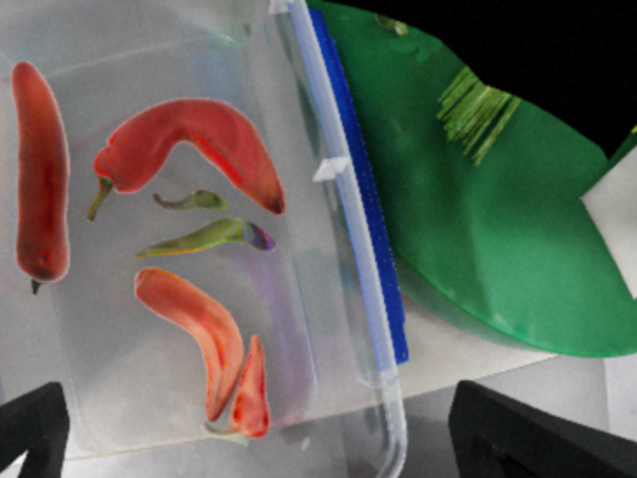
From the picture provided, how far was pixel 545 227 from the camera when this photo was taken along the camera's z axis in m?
0.331

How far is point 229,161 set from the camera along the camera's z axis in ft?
1.090

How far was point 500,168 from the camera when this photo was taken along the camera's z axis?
0.331 metres

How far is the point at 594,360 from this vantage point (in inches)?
38.91

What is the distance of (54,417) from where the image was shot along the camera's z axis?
4.07 inches

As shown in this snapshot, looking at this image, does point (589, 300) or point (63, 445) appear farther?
point (589, 300)

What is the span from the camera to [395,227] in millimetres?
313

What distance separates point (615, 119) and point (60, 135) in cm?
36.5

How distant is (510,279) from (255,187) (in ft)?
0.583

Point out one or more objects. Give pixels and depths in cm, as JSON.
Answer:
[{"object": "small red pepper", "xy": [245, 424], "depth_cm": 31.7}, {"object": "small green chili", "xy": [213, 199], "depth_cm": 35.0}]

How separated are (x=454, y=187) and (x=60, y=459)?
0.279 m

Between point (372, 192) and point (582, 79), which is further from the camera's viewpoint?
point (372, 192)

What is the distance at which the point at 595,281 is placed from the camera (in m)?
0.333

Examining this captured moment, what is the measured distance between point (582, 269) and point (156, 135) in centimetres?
30.4

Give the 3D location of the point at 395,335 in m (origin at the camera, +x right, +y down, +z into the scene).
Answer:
(0.045, 0.055, 0.294)

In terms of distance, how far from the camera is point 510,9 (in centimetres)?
1.7

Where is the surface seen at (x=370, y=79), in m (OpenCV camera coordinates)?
(0.036, -0.104, 0.326)

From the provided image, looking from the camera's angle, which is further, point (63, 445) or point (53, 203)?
point (53, 203)
